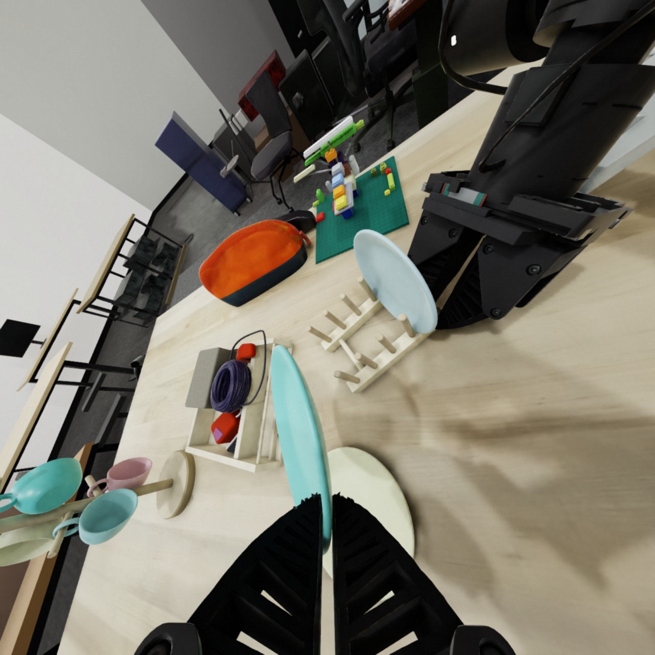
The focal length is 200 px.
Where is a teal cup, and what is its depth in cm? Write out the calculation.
Position in the image: (42, 485)
Opposite edges: (31, 470), (51, 510)
Span in pixels = sqrt((51 - 31)^2 + (510 - 470)^2) = 45 px
Physical span ≈ 5.3 cm
Depth = focal length * physical span / span in pixels = 200 * 5.3 / 45 = 23.6 cm
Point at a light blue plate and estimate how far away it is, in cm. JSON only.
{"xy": [379, 267], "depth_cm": 20.5}
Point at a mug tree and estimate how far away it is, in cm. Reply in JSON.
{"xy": [168, 506], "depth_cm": 33.7}
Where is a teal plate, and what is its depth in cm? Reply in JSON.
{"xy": [295, 387], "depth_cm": 13.2}
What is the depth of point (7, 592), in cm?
82.8
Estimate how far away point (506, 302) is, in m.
0.14
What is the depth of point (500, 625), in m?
0.14
